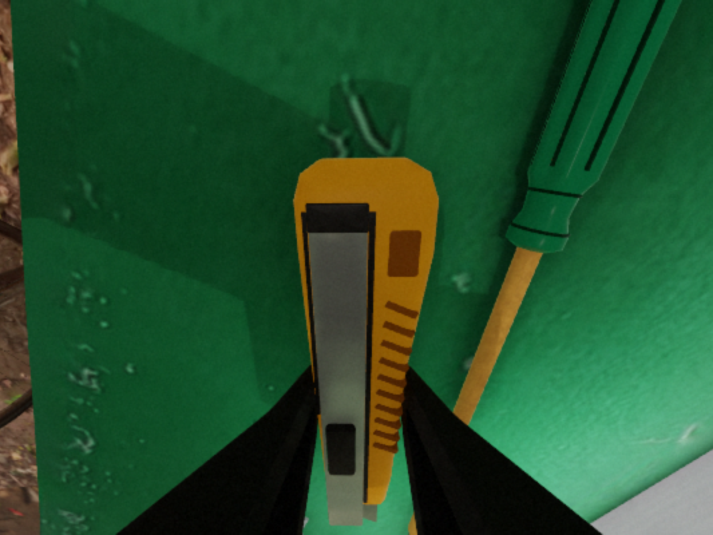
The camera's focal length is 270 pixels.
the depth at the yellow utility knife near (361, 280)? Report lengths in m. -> 0.069
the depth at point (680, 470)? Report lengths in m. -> 0.152
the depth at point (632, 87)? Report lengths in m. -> 0.073
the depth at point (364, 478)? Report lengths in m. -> 0.102
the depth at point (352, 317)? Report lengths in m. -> 0.074
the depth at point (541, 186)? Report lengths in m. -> 0.087
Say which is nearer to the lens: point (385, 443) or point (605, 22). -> point (605, 22)
